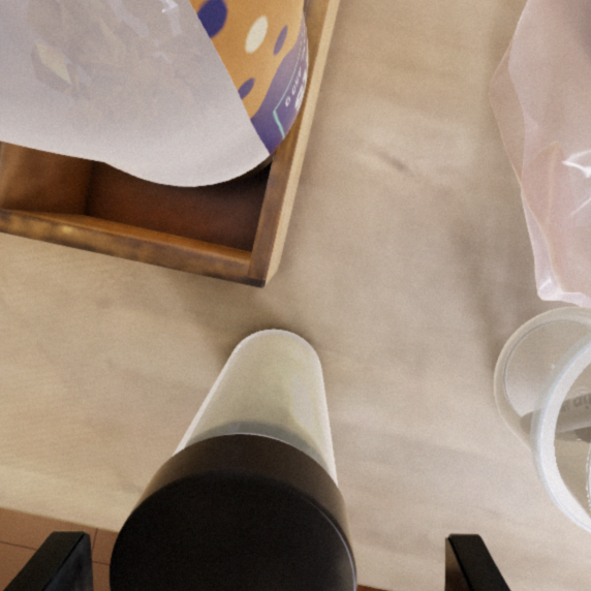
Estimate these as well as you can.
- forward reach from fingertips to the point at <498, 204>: 9.5 cm.
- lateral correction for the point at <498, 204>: Right: 10.4 cm.
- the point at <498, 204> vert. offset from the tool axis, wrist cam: Up: 8.6 cm.
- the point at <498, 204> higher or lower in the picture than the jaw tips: Higher.
